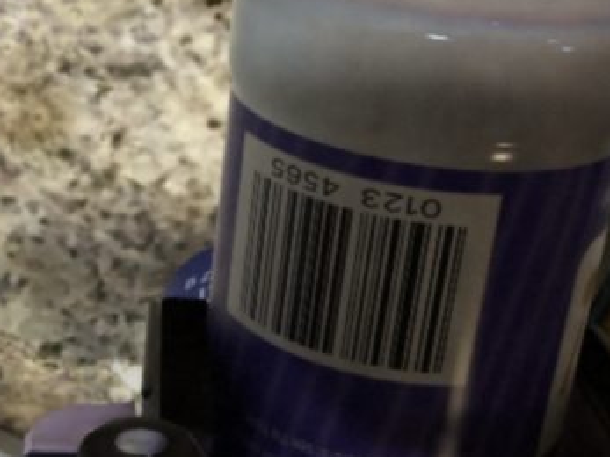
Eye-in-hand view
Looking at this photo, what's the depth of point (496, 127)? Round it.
Point (496, 127) is at a depth of 5 inches.
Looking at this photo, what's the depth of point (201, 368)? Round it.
Point (201, 368) is at a depth of 6 inches.
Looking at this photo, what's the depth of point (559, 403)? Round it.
Point (559, 403) is at a depth of 6 inches.
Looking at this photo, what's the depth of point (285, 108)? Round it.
Point (285, 108) is at a depth of 5 inches.
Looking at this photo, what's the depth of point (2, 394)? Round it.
Point (2, 394) is at a depth of 17 inches.
